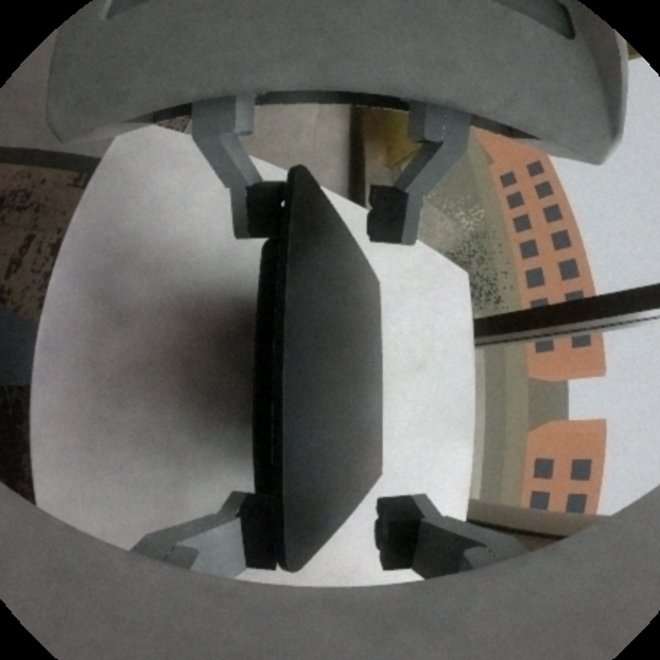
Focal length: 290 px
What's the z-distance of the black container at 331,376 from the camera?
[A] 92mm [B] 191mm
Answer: A
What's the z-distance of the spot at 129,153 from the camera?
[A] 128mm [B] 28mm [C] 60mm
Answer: A
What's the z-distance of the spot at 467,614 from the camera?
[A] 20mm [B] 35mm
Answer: A
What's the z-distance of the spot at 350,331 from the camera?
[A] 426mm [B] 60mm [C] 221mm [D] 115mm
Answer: D
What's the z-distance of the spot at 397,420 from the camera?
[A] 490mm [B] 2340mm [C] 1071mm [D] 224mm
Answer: D
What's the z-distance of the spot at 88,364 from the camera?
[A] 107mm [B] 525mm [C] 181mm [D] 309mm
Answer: A
